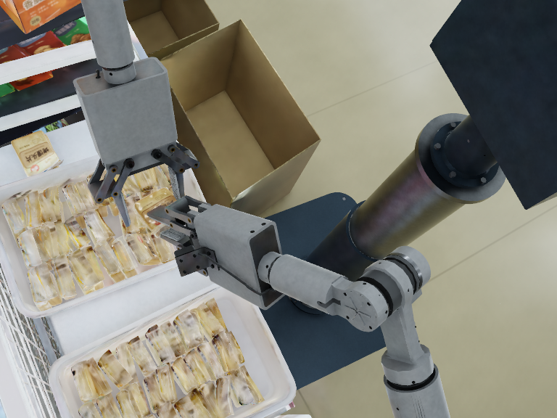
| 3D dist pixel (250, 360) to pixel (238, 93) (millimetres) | 1445 |
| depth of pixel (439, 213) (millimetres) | 1061 |
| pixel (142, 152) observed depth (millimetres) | 710 |
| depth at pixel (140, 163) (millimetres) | 718 |
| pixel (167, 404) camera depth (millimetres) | 849 |
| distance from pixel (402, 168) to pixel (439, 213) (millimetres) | 104 |
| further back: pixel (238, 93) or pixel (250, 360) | pixel (238, 93) |
